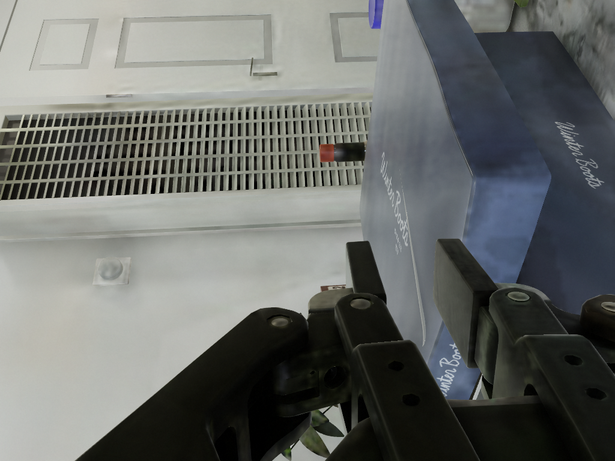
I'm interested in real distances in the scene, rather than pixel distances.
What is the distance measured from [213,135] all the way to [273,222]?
1.060 feet

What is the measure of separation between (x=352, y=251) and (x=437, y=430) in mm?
82

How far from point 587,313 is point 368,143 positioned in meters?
0.455

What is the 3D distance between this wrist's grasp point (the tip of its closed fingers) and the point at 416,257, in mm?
174

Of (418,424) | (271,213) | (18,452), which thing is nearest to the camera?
(418,424)

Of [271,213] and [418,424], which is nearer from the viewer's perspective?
[418,424]

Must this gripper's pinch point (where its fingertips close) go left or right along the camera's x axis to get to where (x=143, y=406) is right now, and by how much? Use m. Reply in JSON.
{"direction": "left", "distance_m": 0.057}

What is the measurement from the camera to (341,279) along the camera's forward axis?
1642 mm

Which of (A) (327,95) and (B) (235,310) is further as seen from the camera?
(A) (327,95)

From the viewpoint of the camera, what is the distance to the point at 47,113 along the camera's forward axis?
68.31 inches

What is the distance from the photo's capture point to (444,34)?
1.065ft

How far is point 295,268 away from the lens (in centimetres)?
166.0

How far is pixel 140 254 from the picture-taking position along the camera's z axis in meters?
1.677

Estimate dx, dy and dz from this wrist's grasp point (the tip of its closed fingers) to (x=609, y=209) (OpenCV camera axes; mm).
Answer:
(147, -24, 152)

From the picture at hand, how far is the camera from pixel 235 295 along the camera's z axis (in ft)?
5.287

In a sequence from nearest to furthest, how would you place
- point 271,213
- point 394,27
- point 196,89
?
point 394,27
point 271,213
point 196,89

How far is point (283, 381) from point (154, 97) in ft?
6.640

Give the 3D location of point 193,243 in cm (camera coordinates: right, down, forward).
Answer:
(-35.0, 4.0, 169.9)

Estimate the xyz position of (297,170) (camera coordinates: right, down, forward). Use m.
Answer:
(-0.029, -0.178, 1.630)

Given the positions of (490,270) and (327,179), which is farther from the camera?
(327,179)

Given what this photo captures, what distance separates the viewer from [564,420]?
8.2cm

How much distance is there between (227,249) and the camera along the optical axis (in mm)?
1690

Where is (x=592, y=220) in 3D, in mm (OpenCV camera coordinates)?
(163, -6, 315)

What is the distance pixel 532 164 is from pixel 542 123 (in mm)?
164

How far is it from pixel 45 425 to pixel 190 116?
0.965 meters

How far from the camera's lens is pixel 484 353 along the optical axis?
130 mm

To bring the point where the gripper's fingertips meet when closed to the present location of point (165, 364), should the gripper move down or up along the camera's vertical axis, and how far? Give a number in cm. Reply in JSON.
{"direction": "down", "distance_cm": 35.3}
